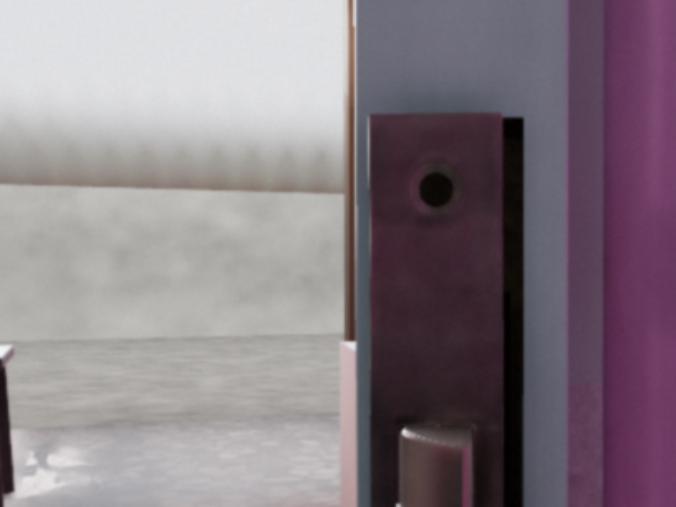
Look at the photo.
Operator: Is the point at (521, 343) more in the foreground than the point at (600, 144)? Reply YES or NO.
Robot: YES
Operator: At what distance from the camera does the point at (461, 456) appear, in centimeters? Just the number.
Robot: 14
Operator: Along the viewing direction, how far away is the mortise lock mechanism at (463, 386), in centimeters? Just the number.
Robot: 15
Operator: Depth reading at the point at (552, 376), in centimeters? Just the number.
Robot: 17
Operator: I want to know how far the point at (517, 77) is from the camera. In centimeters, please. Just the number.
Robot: 17
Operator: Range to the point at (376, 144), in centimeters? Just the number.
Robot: 15
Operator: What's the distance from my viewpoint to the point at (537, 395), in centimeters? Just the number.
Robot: 17
